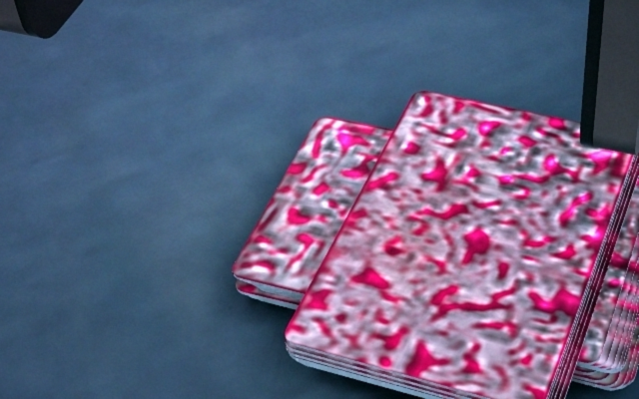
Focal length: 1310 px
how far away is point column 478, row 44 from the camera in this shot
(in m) 0.376 m
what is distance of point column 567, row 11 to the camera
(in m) 0.383 m
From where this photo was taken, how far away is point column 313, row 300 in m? 0.293 m
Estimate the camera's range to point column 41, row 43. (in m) 0.394 m
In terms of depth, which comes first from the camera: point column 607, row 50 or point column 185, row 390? point column 607, row 50
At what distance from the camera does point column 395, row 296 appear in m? 0.292 m
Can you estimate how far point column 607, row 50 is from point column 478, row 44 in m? 0.233 m
